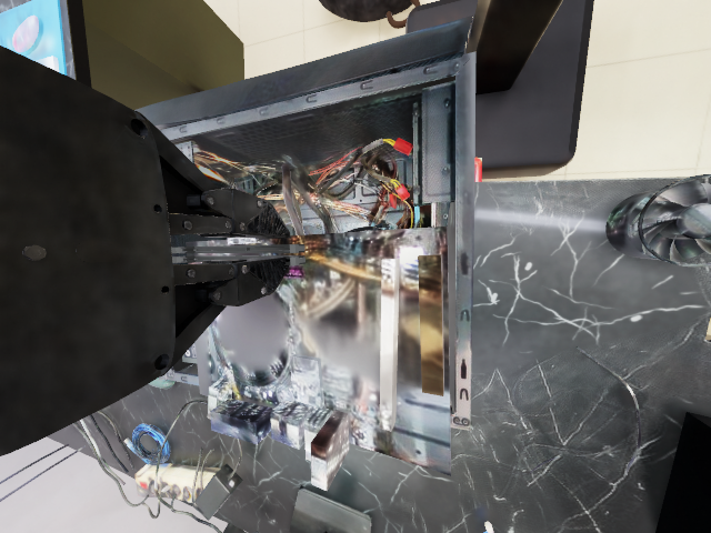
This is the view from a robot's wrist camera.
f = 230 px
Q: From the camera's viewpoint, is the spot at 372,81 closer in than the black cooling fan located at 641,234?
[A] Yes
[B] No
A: [A] Yes
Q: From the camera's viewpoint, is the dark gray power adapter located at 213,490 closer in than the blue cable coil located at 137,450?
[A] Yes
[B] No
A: [A] Yes
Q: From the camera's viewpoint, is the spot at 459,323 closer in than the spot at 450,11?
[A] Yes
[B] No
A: [A] Yes
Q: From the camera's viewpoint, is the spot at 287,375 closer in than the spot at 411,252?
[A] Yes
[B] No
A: [B] No
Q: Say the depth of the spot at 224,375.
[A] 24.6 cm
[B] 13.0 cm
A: [A] 24.6 cm
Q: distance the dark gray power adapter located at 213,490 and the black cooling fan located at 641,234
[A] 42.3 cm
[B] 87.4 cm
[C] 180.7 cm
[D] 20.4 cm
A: [B] 87.4 cm
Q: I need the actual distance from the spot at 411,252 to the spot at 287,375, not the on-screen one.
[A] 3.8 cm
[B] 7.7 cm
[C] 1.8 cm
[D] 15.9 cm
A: [D] 15.9 cm
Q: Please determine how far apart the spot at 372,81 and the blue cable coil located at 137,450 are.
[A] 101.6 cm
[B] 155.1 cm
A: [A] 101.6 cm
